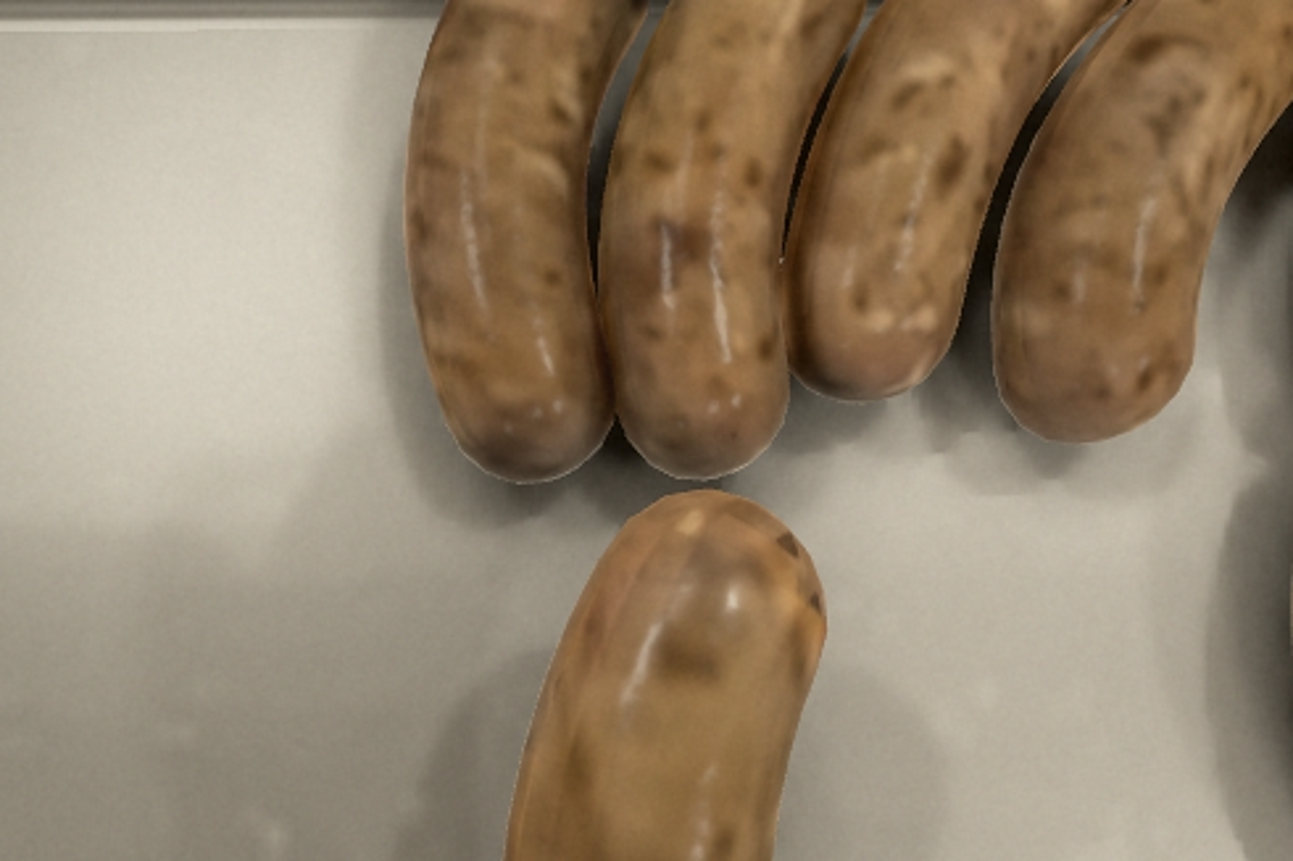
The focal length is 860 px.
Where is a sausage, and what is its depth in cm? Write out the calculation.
Pixel: (630, 701)
Edge pixels: (513, 793), (776, 821)
Size in the image = √((776 − 513)² + (821 − 793)²) = 264 px
Physical size ≈ 3.1 cm
Distance = focal length × physical size ÷ size in the image = 860 × 3.1 ÷ 264 = 10.1 cm
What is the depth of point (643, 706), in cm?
9.4
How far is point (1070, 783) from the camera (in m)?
0.160
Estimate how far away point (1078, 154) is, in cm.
14.7
